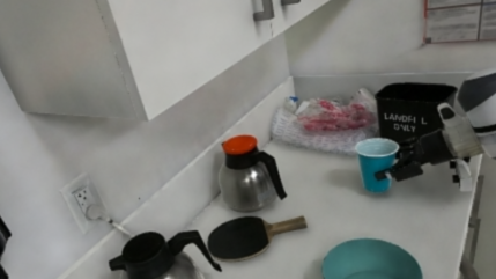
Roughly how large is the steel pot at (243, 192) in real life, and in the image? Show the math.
Actual span ≈ 16.7 cm
Edge pixels: (244, 152), (257, 211)
Span in pixels = √((257 - 244)² + (211 - 152)²) = 60 px
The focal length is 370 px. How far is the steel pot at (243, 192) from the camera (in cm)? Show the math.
Distance from the camera = focal length × actual span / span in pixels = 370 × 16.7 / 60 = 103.0 cm
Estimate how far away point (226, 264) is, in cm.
88.7
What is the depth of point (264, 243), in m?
0.896
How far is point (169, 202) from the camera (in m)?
0.972
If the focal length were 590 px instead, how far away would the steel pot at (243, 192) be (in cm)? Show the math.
Distance from the camera = focal length × actual span / span in pixels = 590 × 16.7 / 60 = 164.2 cm
